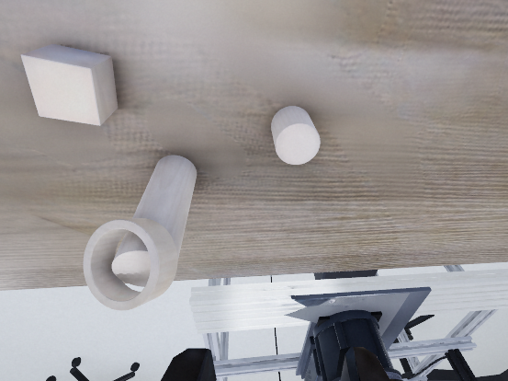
deeper of the light wooden ring and the short light wooden cylinder at (302, 138)	the short light wooden cylinder
the light wooden ring - width	43mm
length estimate for the short light wooden cylinder at (302, 138)	40mm
